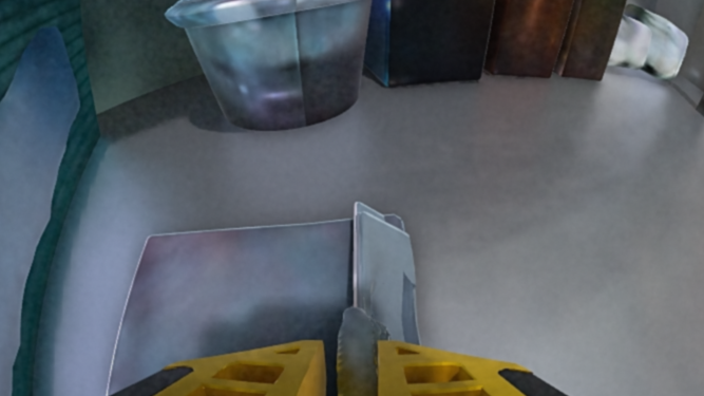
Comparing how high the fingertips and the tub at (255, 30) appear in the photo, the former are lower.
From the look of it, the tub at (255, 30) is 0.13 meters from the camera.
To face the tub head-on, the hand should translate 0.05 meters left and 0.11 meters up.
